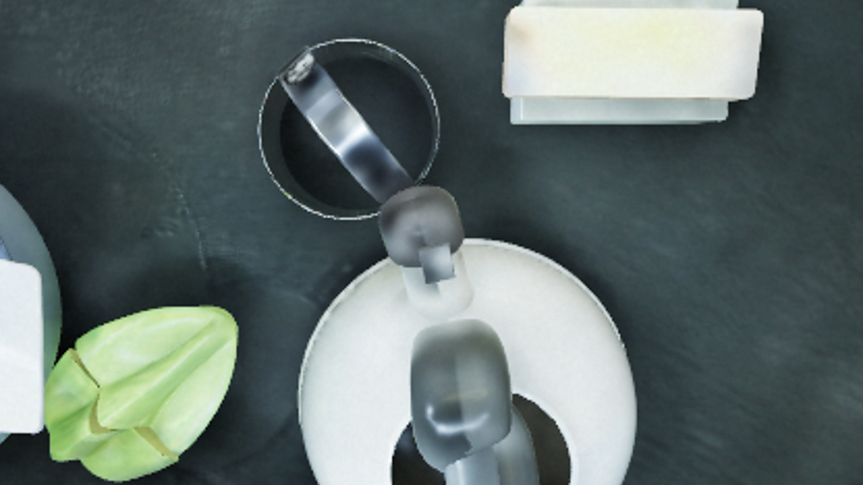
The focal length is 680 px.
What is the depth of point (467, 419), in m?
0.142
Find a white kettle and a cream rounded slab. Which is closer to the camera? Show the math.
White kettle: pixel (490, 365), depth ≈ 14.5 cm
Cream rounded slab: pixel (623, 36), depth ≈ 20.7 cm
Compare the depths: 14.5 < 20.7
Closer: white kettle
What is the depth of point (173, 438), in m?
0.237
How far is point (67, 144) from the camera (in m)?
0.247
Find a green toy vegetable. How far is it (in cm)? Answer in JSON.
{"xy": [79, 409], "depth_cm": 23.4}
